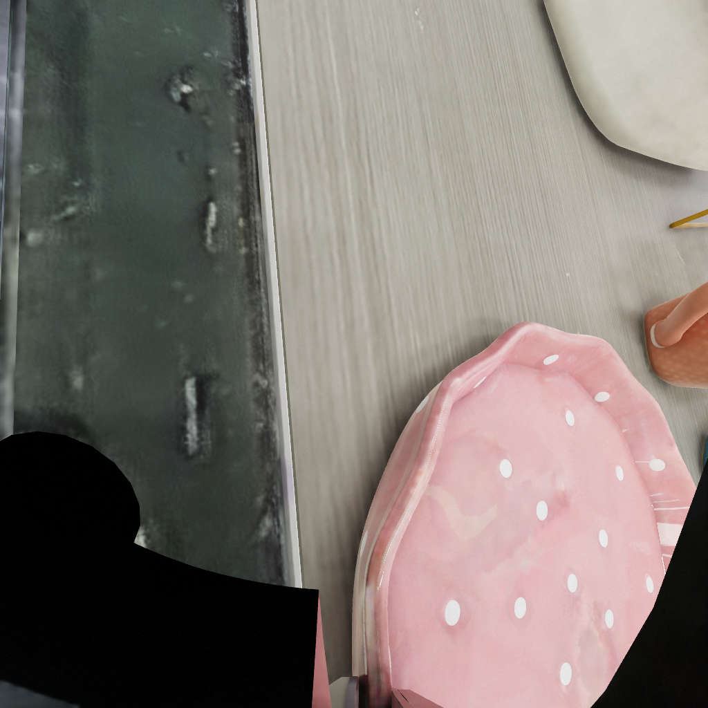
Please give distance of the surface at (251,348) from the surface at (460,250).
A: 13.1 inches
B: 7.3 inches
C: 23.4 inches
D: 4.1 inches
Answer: D
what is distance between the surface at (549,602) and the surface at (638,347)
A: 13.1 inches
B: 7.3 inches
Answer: B
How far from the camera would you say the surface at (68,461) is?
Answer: 0.6 inches
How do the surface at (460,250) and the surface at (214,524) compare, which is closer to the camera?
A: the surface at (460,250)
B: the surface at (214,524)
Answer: B
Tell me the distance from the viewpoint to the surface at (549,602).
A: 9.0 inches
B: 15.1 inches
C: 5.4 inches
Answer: C
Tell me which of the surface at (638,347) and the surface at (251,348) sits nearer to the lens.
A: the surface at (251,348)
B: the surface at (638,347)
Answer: A
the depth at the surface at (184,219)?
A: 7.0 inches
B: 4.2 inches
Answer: B
